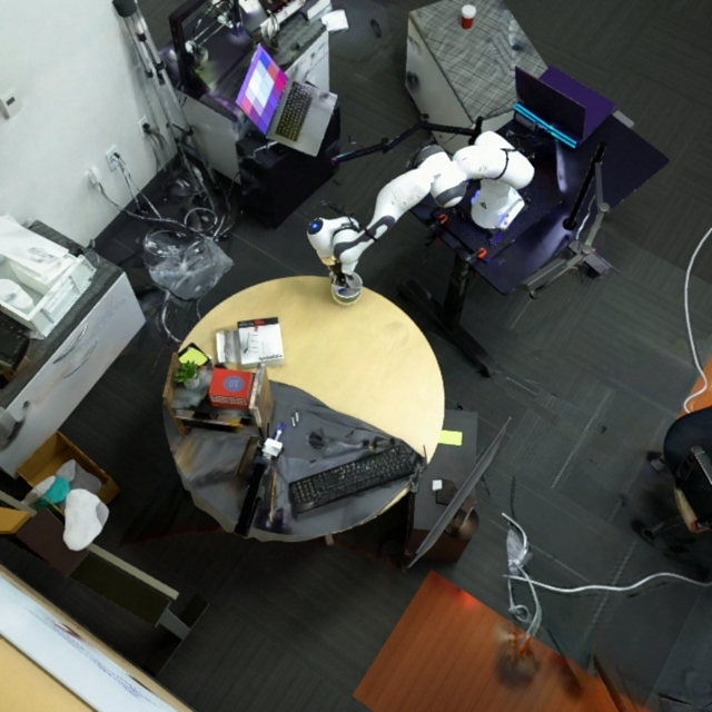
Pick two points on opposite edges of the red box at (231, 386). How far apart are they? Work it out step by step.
Physical size ≈ 13.5 cm
Edges: (229, 408), (233, 370)
Size in the image = sqrt((233 - 229)^2 + (408 - 370)^2) = 38 px
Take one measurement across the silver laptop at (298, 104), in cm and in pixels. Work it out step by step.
Physical size ≈ 43.1 cm
Edges: (242, 82), (330, 118)
Size in the image = sqrt((330 - 242)^2 + (118 - 82)^2) = 95 px
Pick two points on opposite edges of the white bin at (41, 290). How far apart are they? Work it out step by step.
Physical size ≈ 33.5 cm
Edges: (8, 314), (50, 241)
Size in the image = sqrt((50 - 8)^2 + (314 - 241)^2) = 84 px
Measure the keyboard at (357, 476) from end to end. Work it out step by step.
Physical size ≈ 43.9 cm
Edges: (292, 499), (410, 458)
Size in the image = sqrt((410 - 292)^2 + (499 - 458)^2) = 125 px
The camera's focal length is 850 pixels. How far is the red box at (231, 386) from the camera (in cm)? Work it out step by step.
Distance from the camera = focal length * physical size / size in the image = 850 * 13.5 / 38 = 302.0 cm
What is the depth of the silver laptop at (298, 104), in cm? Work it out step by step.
Distance from the camera = focal length * physical size / size in the image = 850 * 43.1 / 95 = 385.6 cm
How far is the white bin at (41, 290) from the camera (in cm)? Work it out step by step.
Distance from the camera = focal length * physical size / size in the image = 850 * 33.5 / 84 = 339.0 cm
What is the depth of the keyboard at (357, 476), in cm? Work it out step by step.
Distance from the camera = focal length * physical size / size in the image = 850 * 43.9 / 125 = 298.5 cm
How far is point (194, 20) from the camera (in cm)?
415.6
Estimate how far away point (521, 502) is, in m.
3.778
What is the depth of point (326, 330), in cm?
332.2
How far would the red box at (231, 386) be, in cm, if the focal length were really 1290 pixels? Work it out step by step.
Distance from the camera = focal length * physical size / size in the image = 1290 * 13.5 / 38 = 458.3 cm
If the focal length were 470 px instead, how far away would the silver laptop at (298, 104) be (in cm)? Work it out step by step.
Distance from the camera = focal length * physical size / size in the image = 470 * 43.1 / 95 = 213.2 cm
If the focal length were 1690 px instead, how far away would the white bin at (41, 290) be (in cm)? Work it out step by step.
Distance from the camera = focal length * physical size / size in the image = 1690 * 33.5 / 84 = 674.0 cm
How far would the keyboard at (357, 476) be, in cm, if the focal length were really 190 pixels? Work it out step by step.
Distance from the camera = focal length * physical size / size in the image = 190 * 43.9 / 125 = 66.7 cm
